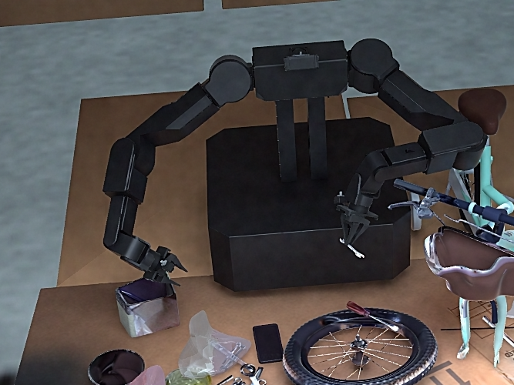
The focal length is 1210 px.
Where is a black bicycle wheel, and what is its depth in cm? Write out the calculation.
Location: (401, 382)
Opposite edges: (282, 363), (437, 347)
Size in pixels = sqrt((437 - 282)**2 + (363 - 347)**2) = 156 px
True size ~ 43.2 cm
Depth = focal length * true size / size in pixels = 1210 * 43.2 / 156 = 335.1 cm
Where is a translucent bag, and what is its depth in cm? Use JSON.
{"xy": [209, 357], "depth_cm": 343.5}
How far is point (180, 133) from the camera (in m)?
3.436
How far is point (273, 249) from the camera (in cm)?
357.4
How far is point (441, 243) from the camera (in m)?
3.173
